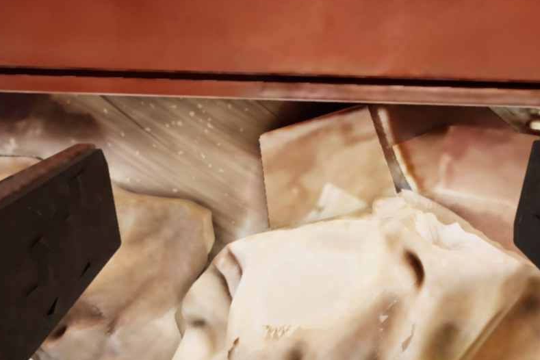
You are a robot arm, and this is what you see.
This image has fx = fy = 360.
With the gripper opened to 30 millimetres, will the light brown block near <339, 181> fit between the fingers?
No.

